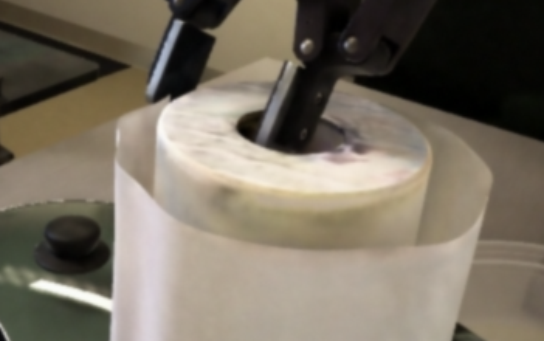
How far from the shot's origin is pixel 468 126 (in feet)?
3.62

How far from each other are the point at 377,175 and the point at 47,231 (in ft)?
1.39

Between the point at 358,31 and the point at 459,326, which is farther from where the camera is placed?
the point at 459,326

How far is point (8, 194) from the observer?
2.652ft

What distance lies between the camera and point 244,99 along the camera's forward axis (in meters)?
0.34

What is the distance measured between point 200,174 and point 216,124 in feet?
0.12

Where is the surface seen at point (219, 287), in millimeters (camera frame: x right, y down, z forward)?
(-16, 35, 249)

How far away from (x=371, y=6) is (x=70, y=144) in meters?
0.68

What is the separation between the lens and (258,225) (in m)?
0.28

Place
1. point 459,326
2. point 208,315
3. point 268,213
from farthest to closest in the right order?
point 459,326, point 268,213, point 208,315

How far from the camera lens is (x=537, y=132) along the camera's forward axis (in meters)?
1.16

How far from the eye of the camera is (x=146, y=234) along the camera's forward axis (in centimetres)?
26.7

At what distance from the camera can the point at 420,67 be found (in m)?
1.22

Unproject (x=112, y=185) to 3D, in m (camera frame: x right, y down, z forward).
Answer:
(-0.163, 0.015, 0.849)

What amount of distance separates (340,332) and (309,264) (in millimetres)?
29

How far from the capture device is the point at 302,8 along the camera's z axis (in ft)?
1.01

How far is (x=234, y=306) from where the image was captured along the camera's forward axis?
25.0 cm

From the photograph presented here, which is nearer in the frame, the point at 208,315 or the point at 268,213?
the point at 208,315

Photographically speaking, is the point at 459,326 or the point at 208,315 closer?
the point at 208,315

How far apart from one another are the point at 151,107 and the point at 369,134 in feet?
0.28

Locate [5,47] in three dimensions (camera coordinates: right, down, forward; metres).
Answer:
(-0.338, -0.156, 1.045)

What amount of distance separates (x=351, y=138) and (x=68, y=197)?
550 mm

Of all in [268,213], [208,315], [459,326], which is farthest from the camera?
[459,326]
